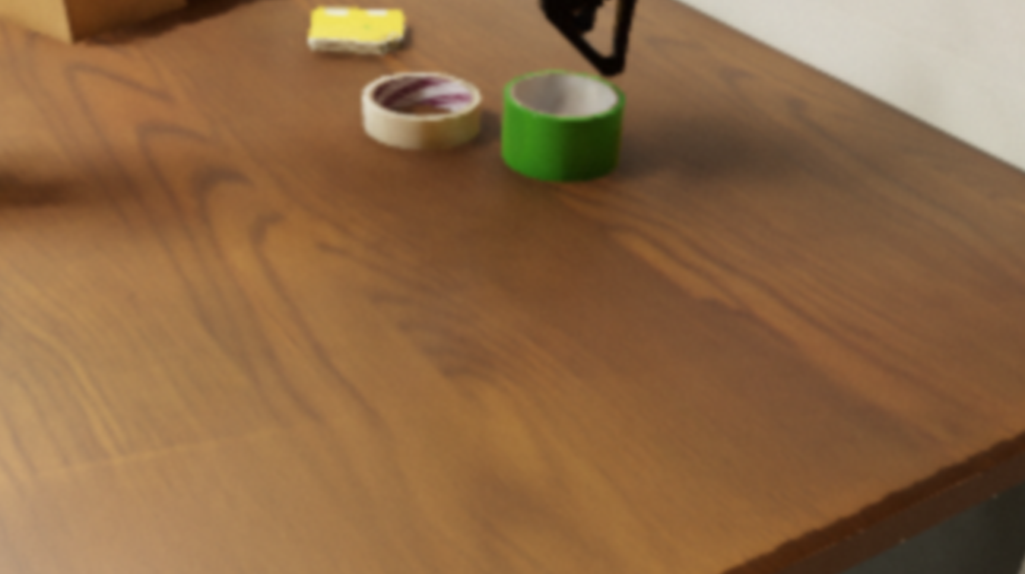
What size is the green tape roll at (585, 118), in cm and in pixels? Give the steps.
Actual size ≈ 8.7 cm
Opposite edges: (501, 121), (621, 132)
Size in pixels = √((621 − 501)² + (132 − 121)²) = 121 px
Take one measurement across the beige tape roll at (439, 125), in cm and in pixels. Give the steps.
Actual size ≈ 8.4 cm
Opposite edges: (365, 110), (479, 110)
Size in pixels = 479 − 365 = 114 px
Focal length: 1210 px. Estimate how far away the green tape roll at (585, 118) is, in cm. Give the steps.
Distance from the camera = focal length × actual size / size in pixels = 1210 × 8.7 / 121 = 87.0 cm
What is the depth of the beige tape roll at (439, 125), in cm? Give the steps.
Distance from the camera = focal length × actual size / size in pixels = 1210 × 8.4 / 114 = 89.2 cm
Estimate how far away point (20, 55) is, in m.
1.002
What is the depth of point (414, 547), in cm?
56.2
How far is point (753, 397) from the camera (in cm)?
67.5
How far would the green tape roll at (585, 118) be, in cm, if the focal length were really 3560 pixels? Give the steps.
Distance from the camera = focal length × actual size / size in pixels = 3560 × 8.7 / 121 = 256.0 cm
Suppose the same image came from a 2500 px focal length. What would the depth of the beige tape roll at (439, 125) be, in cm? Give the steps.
Distance from the camera = focal length × actual size / size in pixels = 2500 × 8.4 / 114 = 184.2 cm
